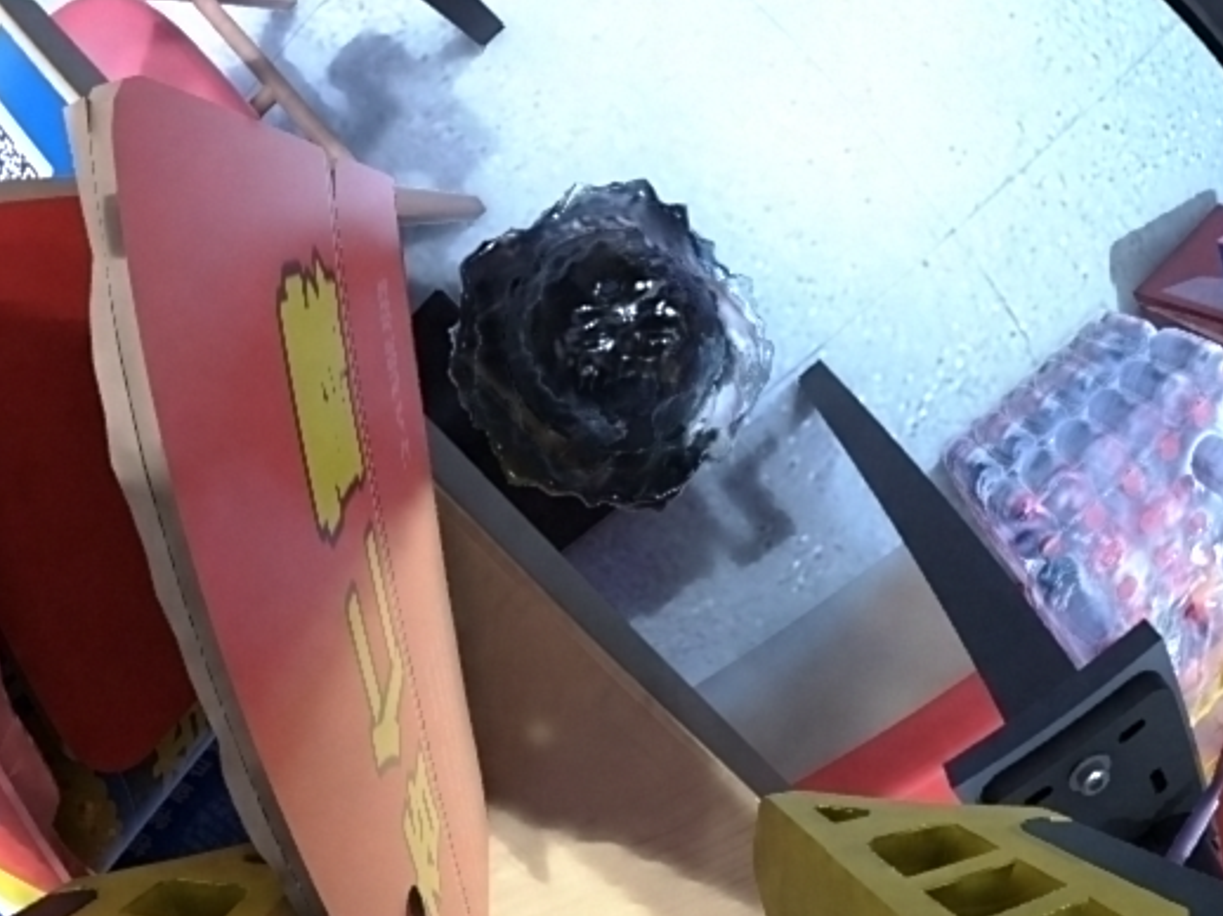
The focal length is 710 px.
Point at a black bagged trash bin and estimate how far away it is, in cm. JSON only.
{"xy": [567, 371], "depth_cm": 87.4}
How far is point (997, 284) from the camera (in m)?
0.76
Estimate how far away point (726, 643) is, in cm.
102.0
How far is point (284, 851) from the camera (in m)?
0.06
